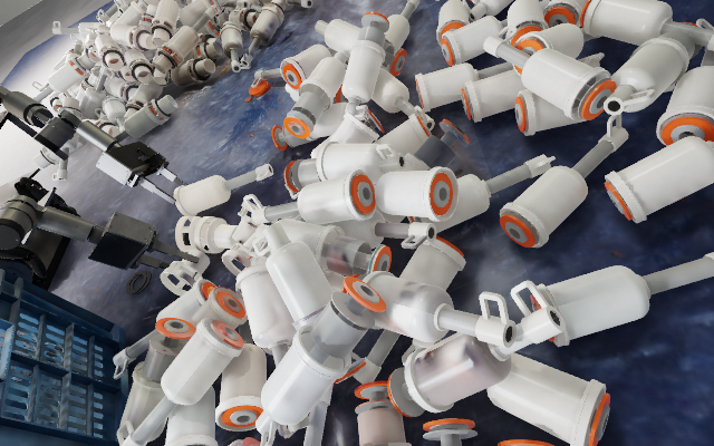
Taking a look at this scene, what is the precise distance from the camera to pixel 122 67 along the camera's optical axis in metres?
1.559

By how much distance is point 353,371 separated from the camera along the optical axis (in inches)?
23.01

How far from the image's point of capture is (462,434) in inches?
20.52

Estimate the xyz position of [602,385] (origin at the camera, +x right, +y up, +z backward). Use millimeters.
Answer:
(276, -182, -477)

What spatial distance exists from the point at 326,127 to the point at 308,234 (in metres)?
0.400

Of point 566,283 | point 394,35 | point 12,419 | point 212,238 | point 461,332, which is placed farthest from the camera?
point 394,35

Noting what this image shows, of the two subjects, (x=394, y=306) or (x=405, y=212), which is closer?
(x=394, y=306)

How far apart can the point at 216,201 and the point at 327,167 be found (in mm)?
398

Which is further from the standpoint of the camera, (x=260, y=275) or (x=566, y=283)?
(x=260, y=275)

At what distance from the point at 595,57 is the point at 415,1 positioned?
60.2cm

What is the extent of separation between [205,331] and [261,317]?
93mm

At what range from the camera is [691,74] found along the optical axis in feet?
2.147

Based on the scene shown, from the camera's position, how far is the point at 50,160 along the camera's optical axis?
1.635 m

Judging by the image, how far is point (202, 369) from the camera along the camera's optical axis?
25.51 inches

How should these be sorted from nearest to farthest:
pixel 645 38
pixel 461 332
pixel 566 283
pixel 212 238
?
pixel 461 332 < pixel 566 283 < pixel 645 38 < pixel 212 238

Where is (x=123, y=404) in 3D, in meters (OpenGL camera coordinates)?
(-0.450, -0.349, -0.816)

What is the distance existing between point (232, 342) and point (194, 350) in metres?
0.057

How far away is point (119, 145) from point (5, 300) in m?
0.444

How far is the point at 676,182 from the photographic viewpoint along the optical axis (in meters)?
0.561

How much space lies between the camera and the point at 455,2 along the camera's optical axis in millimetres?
1038

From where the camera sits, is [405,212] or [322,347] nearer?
[322,347]

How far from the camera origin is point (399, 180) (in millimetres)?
659

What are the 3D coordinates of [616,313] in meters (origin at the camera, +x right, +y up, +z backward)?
(0.317, -0.111, -0.518)
